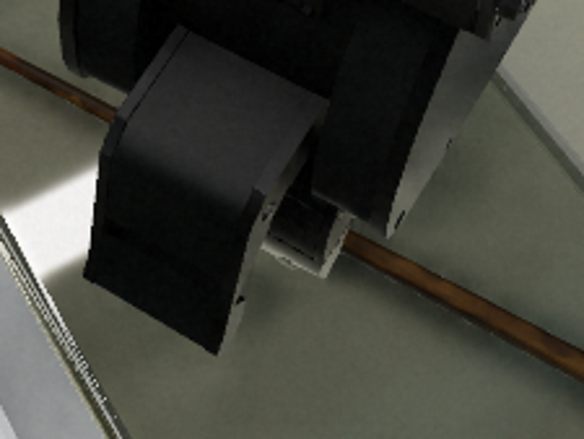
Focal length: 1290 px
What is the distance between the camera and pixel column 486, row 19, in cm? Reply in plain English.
Somewhere near 19.3cm.

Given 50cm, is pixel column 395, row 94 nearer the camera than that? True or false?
true

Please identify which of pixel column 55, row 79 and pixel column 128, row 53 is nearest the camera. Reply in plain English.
Pixel column 128, row 53 is in front.

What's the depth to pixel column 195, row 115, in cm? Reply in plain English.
The depth is 23.4cm.

